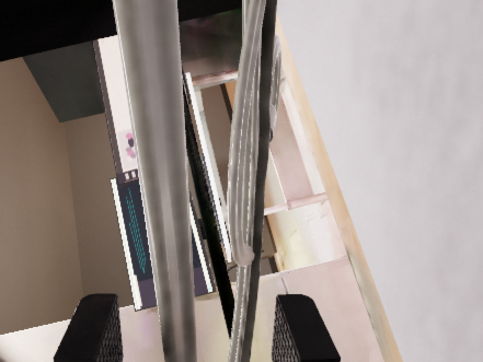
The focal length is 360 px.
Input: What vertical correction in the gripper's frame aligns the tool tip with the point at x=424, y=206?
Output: 1.1 in down.
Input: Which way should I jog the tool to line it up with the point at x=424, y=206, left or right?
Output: Right.
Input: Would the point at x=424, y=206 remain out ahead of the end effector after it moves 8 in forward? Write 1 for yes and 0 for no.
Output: 0
